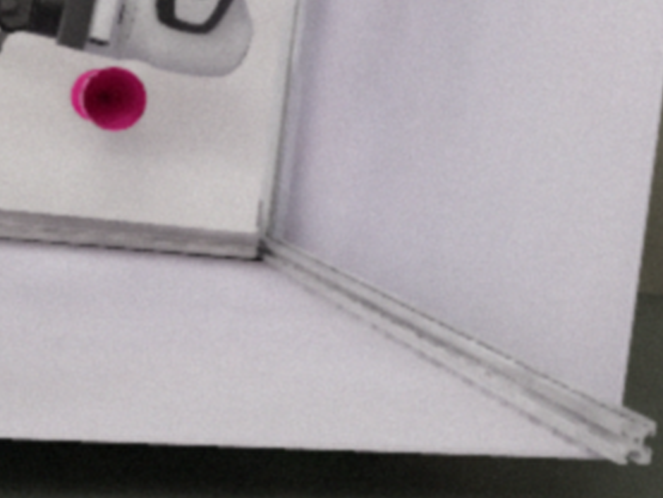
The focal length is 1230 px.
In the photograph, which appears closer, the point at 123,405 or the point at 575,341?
the point at 123,405

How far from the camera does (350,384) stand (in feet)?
3.756

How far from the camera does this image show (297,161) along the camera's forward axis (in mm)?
1910

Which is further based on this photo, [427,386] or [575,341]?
[427,386]

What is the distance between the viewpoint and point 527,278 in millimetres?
1178

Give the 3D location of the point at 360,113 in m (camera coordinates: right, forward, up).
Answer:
(0.039, 1.661, 0.183)

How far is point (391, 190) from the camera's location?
5.017 feet

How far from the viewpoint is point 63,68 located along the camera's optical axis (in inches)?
68.77

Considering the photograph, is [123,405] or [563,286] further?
[563,286]

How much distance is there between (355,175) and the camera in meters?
1.657

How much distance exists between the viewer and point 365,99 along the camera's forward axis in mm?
1648

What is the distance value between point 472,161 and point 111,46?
397mm

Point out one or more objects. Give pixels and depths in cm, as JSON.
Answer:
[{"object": "pink wine glass", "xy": [94, 94], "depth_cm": 169.8}]

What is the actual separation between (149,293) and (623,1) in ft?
2.327

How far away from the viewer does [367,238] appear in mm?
1594

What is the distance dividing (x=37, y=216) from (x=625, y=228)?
1.019 metres

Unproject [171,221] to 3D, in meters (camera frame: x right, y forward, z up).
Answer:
(-0.236, 1.828, 0.041)

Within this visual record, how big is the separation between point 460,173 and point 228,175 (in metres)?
0.585
